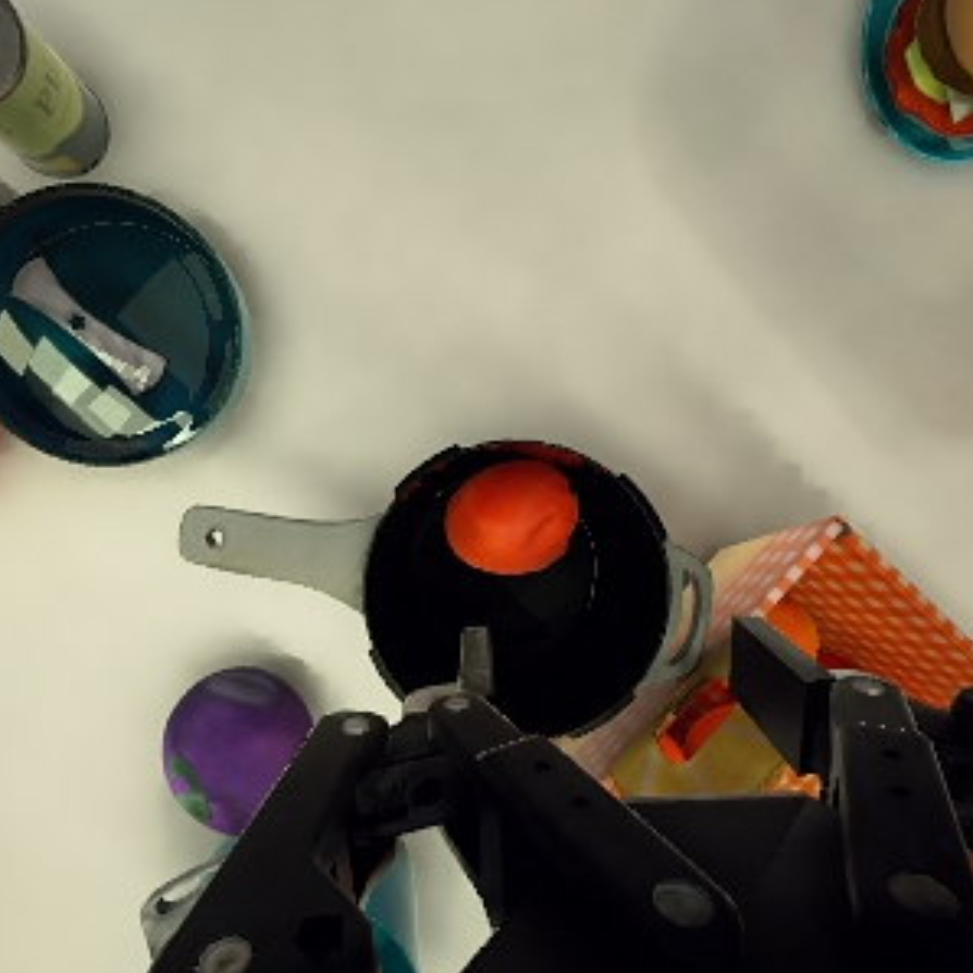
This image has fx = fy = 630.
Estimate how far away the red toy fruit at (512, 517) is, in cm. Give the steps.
Actual span ~ 5.4 cm
Endpoints: (447, 517), (577, 517)
Span in the image = 577 - 447 = 130 px
Distance = focal length * actual span / span in the image = 630 * 5.4 / 130 = 26.2 cm
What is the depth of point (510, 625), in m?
0.313
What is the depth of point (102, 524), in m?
0.299
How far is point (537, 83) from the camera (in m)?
0.289
